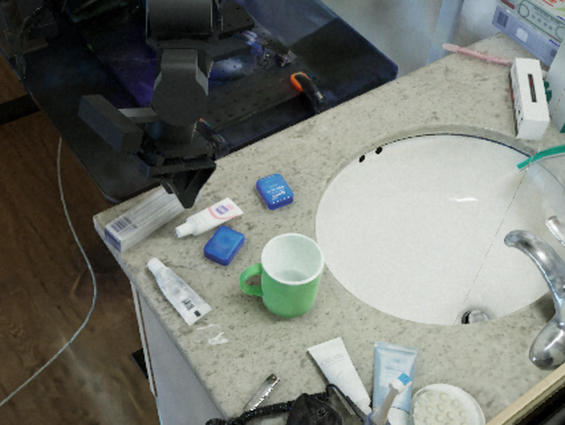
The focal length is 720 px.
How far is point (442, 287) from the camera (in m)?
1.130
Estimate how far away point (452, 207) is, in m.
1.211
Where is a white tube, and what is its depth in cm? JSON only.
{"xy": [222, 214], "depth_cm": 100.0}
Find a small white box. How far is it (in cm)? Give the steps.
Location: (527, 83)
Opposite edges: (512, 101), (546, 97)
Size in the image = sqrt((546 - 512)^2 + (101 - 97)^2) = 34 px
Actual size: about 5.5 cm
Depth = focal length * actual size / size in the image = 720 * 5.5 / 34 = 116.5 cm
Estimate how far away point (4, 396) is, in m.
1.705
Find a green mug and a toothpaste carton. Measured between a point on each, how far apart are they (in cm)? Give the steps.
Green mug: at (291, 253), depth: about 91.6 cm
Toothpaste carton: at (165, 207), depth: about 97.4 cm
Offset in the image plane: about 18.2 cm
Depth offset = 97.4 - 91.6 = 5.8 cm
Distance = sqrt(offset in the image plane^2 + depth offset^2) = sqrt(18.2^2 + 5.8^2) = 19.1 cm
